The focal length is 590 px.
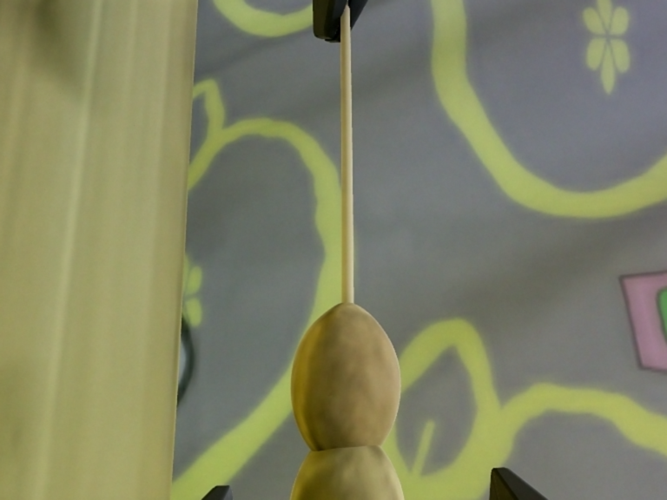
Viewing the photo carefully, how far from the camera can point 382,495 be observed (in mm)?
117

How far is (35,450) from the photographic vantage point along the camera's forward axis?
0.183 metres

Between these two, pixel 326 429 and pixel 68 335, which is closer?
pixel 326 429

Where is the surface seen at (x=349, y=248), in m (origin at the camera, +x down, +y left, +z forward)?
(0.000, -0.004, 0.148)

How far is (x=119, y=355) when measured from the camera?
0.236m

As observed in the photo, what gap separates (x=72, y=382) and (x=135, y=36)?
0.164 metres

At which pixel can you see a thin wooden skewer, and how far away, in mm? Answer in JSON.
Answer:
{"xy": [346, 287], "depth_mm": 143}

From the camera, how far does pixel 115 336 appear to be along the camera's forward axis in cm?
23.5

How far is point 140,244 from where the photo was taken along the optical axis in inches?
10.32

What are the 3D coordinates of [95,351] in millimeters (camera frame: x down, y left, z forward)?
(38, 89, 220)

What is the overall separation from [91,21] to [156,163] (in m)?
0.070

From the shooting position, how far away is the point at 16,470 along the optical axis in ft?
0.573

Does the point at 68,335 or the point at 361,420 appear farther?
the point at 68,335

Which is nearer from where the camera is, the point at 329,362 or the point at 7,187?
the point at 329,362

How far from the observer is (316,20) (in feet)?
0.631

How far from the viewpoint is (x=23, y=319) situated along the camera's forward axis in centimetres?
18.5

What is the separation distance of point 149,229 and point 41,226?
7.6 cm

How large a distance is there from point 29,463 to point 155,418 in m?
0.080
